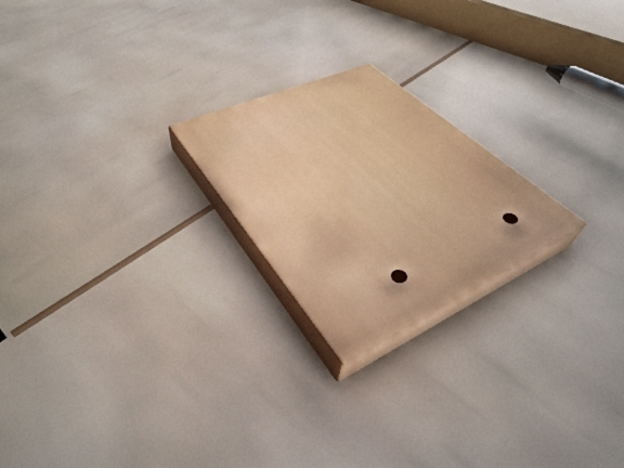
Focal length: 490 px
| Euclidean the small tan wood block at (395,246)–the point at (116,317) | 0.06 m. |
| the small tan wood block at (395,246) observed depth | 0.10 m. |
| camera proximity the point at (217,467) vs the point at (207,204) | The point at (217,467). |
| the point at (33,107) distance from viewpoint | 0.14 m. |
